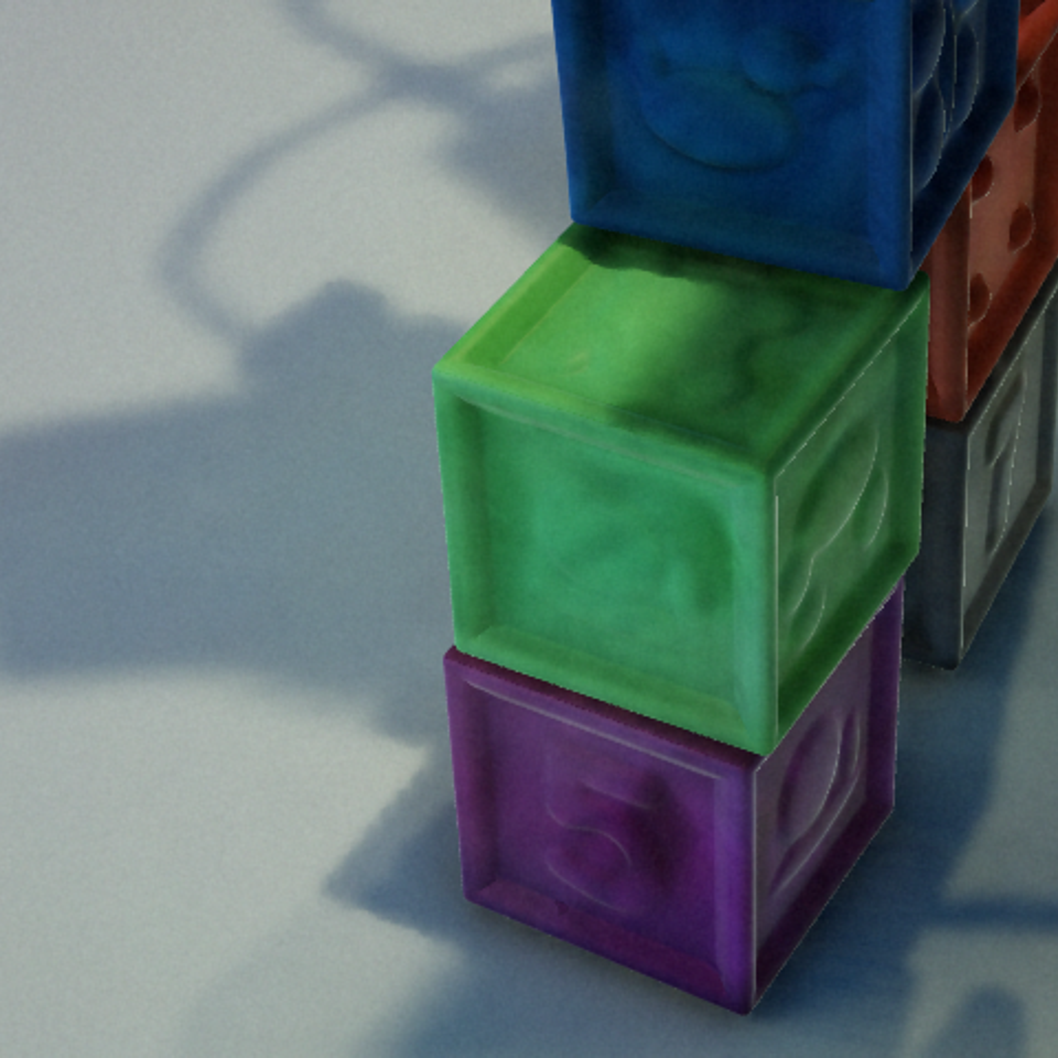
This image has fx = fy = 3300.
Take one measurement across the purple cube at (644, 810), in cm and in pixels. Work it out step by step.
Real size: about 7.4 cm
Edge pixels: (458, 827), (894, 789)
Size in pixels = sqrt((894 - 458)^2 + (827 - 789)^2) = 438 px
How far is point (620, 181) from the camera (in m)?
0.494
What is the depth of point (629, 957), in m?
0.524
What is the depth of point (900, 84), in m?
0.457
